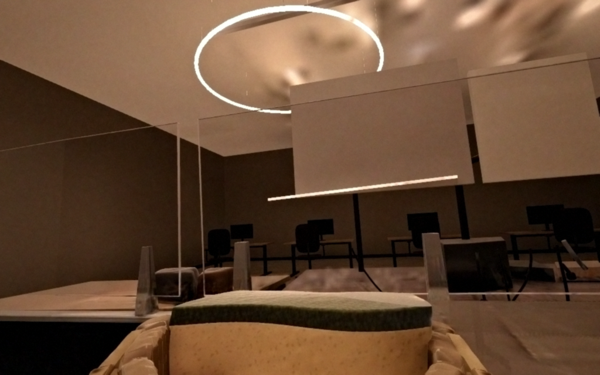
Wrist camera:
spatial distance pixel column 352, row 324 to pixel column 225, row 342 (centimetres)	5.3
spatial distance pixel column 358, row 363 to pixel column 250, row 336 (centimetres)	4.3
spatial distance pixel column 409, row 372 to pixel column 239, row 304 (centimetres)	6.6
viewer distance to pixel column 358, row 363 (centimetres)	9.4
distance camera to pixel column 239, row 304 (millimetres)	117
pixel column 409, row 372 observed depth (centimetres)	9.3
